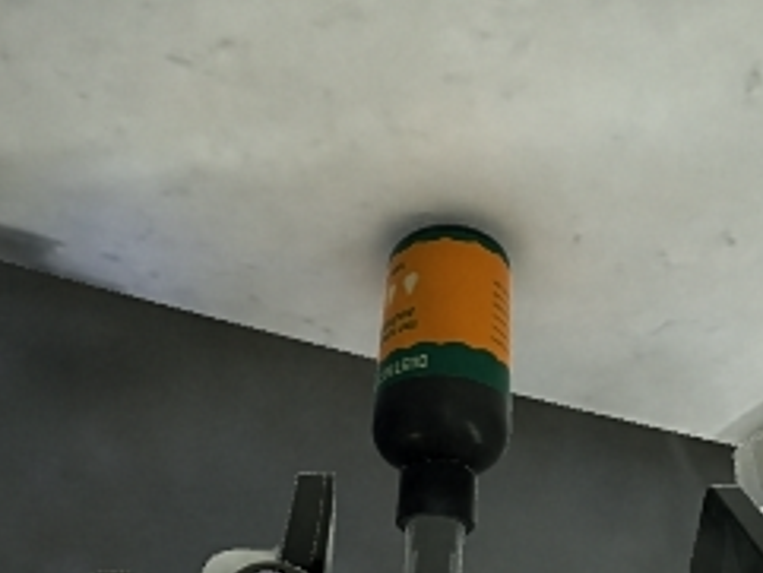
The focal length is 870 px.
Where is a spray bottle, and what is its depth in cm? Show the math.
Position in the image: (419, 413)
Opposite edges: (376, 379), (508, 379)
Size in pixels = 508 - 376 = 132 px
True size ≈ 4.2 cm
Depth = focal length * true size / size in pixels = 870 * 4.2 / 132 = 27.7 cm
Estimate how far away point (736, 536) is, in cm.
13.9
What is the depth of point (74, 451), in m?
0.341
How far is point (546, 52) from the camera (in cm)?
24.2
